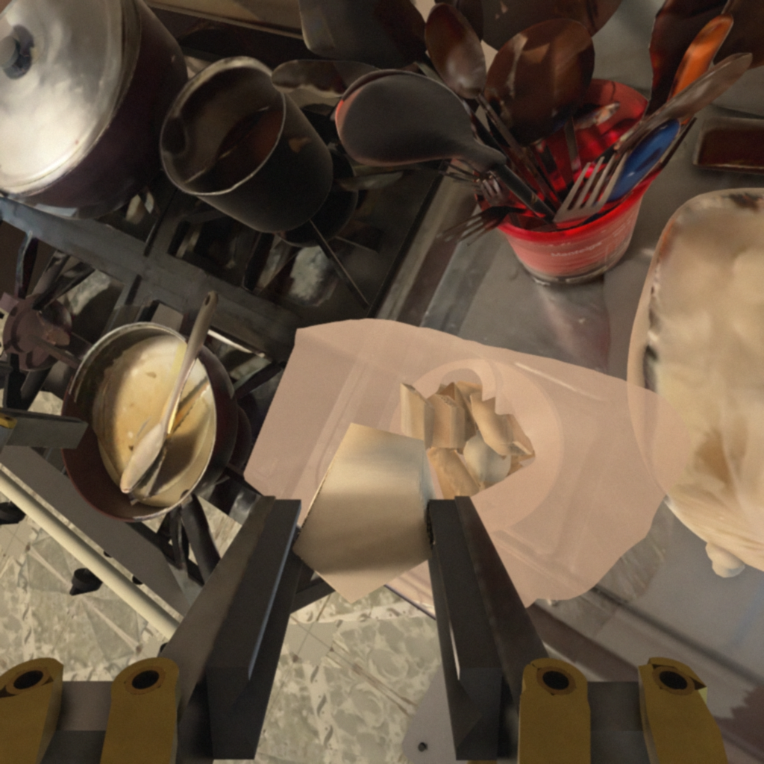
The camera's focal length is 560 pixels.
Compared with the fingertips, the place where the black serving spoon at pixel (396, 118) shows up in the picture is higher.
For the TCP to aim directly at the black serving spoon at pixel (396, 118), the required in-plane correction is 1.0 centimetres right and 12.8 centimetres up.
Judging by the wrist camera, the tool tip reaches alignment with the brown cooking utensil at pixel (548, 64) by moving up.
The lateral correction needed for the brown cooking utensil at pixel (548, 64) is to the right.
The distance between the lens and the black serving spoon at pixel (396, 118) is 21.4 centimetres.
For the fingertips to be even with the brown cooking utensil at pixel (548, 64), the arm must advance 20.1 centimetres.
